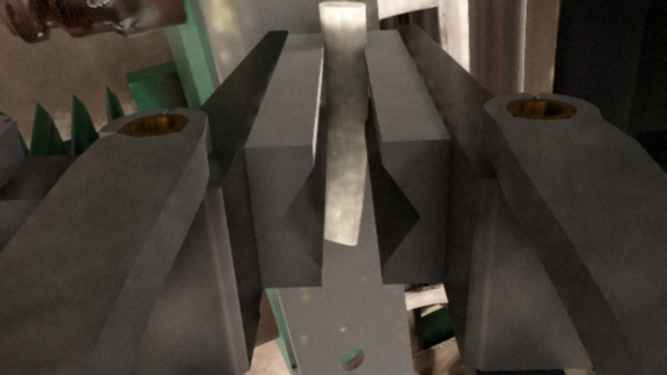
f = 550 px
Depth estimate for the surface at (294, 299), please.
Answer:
Close to 6.7 in.
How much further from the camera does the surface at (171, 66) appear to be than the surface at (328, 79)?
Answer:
Looks like 32.8 in.
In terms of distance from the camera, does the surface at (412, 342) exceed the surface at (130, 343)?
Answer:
yes
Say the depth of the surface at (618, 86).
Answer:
23.6 in.
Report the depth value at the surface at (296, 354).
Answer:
I'd estimate 7.1 in.
